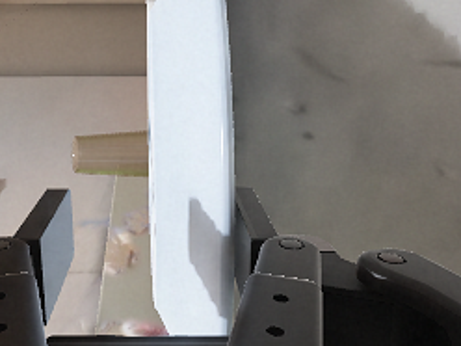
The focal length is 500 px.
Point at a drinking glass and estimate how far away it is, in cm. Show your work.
Position in the image: (114, 160)
Opposite edges: (110, 134), (110, 174)
Apparent span = 174 − 134 = 40 px
Actual span ≈ 5.3 cm
Distance from the camera = focal length × actual span ÷ apparent span = 500 × 5.3 ÷ 40 = 66.2 cm
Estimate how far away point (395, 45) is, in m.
0.159
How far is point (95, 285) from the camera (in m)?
0.543
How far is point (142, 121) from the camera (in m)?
0.978
